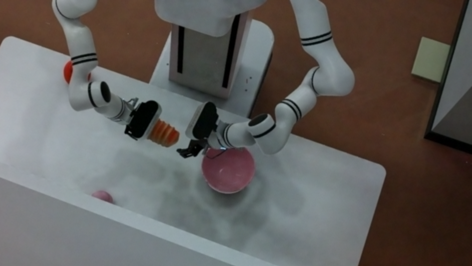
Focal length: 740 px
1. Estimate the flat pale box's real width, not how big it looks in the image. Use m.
0.12 meters
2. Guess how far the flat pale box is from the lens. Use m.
3.01 meters
